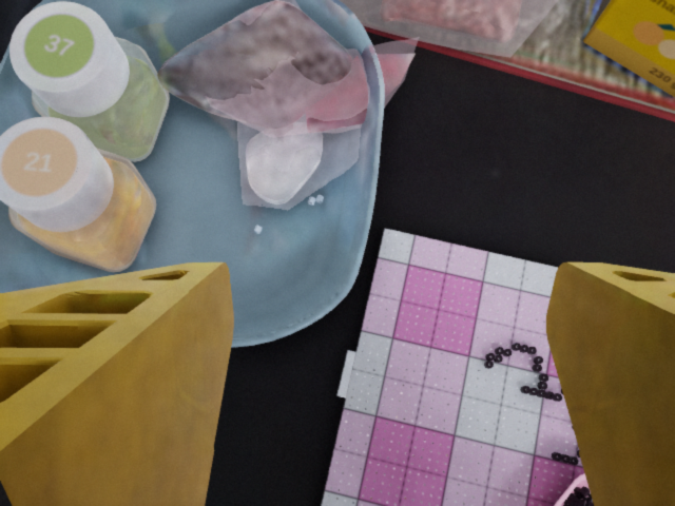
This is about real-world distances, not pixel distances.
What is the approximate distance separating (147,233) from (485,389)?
132 millimetres

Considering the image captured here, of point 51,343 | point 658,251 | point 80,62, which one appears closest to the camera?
point 51,343

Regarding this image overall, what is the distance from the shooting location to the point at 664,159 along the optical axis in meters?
0.224

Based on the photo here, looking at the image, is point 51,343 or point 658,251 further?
point 658,251

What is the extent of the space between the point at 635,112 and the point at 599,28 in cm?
3.5

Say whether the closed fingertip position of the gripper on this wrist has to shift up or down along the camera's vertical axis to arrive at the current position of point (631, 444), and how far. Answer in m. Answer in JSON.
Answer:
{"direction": "down", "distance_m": 0.017}

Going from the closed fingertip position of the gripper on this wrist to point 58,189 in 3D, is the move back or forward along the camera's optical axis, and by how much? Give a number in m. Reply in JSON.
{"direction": "forward", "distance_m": 0.061}

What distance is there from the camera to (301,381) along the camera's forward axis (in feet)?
0.674

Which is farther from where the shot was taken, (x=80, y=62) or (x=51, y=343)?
(x=80, y=62)

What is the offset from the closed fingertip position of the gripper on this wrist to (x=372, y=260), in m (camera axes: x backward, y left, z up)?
(-0.119, -0.005, 0.003)

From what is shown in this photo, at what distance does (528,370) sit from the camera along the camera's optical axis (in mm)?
202

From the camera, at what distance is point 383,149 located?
8.87 inches

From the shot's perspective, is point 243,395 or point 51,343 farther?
point 243,395

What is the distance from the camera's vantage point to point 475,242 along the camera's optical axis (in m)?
0.217

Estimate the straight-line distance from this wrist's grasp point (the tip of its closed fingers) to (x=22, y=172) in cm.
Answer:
11.5

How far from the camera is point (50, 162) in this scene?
160 millimetres

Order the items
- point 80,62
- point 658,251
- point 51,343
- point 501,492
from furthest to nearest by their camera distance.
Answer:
point 658,251, point 501,492, point 80,62, point 51,343

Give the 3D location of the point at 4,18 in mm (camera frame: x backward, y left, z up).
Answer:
(-240, 135, 95)

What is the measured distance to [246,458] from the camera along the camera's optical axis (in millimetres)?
200

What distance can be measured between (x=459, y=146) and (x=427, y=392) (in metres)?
0.093

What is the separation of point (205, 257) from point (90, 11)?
0.086m

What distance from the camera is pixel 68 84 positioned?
0.167 m

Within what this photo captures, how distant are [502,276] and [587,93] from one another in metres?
0.083

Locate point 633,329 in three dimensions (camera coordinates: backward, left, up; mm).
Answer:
(-72, -36, -9)

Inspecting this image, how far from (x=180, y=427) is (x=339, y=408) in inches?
5.40

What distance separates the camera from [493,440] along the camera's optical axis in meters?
0.197

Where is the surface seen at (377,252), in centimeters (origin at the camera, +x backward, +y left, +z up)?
(-21.6, -1.4, 0.0)
